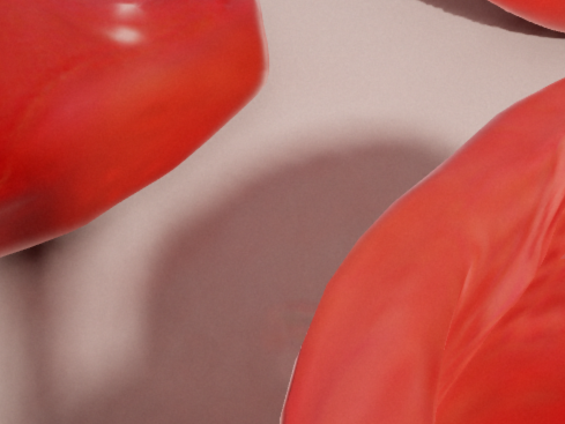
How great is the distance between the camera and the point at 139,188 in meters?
0.512

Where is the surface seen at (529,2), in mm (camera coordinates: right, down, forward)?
(152, -128, 570)

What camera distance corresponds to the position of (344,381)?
16.3cm

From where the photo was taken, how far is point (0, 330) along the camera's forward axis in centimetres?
48.8

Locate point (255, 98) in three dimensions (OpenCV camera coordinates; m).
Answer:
(-0.017, -0.071, 0.583)

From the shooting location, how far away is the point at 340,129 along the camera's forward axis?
58.1 centimetres

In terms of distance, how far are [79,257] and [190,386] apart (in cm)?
9.7

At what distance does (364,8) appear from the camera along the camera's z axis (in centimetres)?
63.2

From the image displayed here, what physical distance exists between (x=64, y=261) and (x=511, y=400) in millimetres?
273

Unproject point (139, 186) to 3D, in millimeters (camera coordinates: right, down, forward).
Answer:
(-79, -14, 510)

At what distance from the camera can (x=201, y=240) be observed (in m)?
0.530

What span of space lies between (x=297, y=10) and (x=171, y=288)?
0.721 ft

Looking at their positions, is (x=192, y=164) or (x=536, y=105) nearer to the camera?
(x=536, y=105)

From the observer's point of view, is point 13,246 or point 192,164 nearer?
point 13,246

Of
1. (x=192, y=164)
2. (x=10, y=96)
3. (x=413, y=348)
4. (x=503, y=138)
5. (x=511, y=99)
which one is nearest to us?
(x=413, y=348)

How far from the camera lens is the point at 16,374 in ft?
1.569

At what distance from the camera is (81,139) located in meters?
0.469

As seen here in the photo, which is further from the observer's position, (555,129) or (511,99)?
(511,99)

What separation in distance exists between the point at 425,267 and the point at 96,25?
0.357m

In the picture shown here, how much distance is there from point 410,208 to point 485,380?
0.152 meters

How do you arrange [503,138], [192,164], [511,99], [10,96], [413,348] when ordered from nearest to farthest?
1. [413,348]
2. [503,138]
3. [10,96]
4. [192,164]
5. [511,99]

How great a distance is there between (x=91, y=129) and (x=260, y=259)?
123 millimetres

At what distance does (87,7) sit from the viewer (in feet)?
1.614
